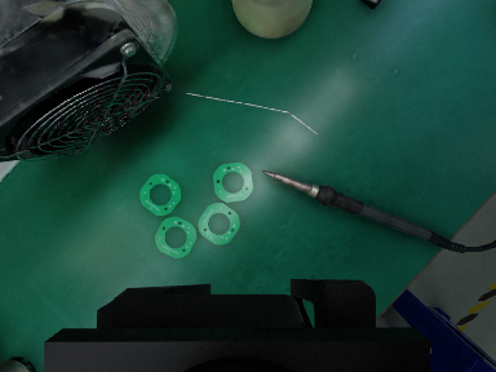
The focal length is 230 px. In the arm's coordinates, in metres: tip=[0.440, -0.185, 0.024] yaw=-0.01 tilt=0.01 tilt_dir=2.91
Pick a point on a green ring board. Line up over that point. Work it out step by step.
Green ring board: pixel (144, 196)
Spot straight below the gripper: (254, 255)
Gap right in the picture ≈ -0.117 m
Gap up in the picture ≈ 0.063 m
Picture right, in the arm's axes = (cos(yaw), sin(yaw)) = (cos(-0.01), sin(-0.01)) = (1.000, -0.010)
Picture up, in the arm's axes = (-sin(yaw), cos(yaw)) = (0.010, 1.000)
Move = gap right × picture right + gap up × picture up = -0.117 × (1.000, -0.010) + 0.063 × (0.010, 1.000) = (-0.116, 0.064) m
Goal = tip + move = (0.440, -0.185) + (-0.116, 0.064) = (0.324, -0.121) m
Distance to move = √((-0.116)² + 0.064²) = 0.132 m
Lined up before the move (within 0.02 m)? 0.132 ≥ 0.02, so no
